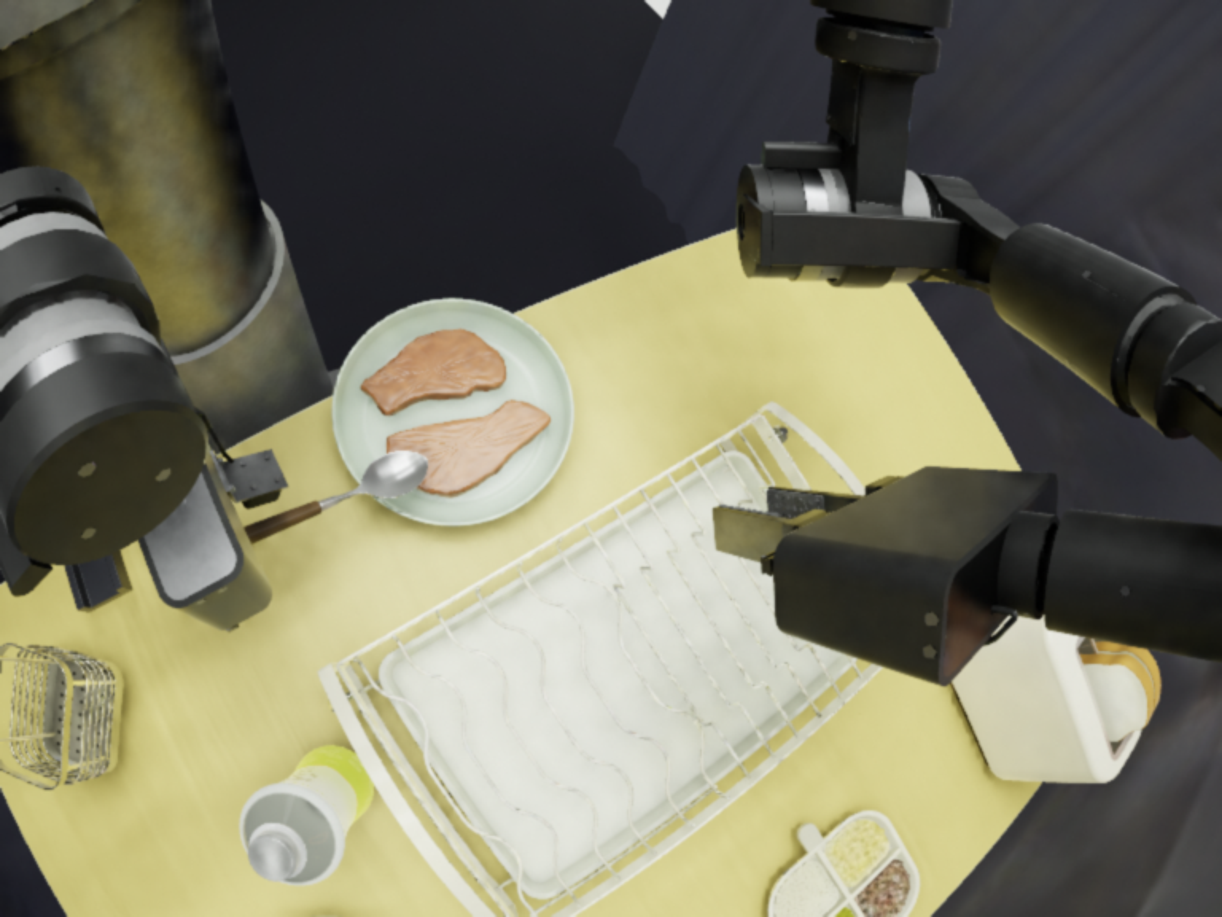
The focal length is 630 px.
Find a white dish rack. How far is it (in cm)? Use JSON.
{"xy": [379, 779], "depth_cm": 32.3}
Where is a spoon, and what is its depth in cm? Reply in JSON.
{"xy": [411, 467], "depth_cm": 46.5}
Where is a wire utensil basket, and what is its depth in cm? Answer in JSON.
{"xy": [66, 739], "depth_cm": 29.0}
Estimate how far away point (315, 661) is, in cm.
44.5
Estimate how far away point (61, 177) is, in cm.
11.8
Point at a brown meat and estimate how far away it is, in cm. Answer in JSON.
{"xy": [417, 366], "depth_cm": 52.4}
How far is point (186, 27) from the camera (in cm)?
21.1
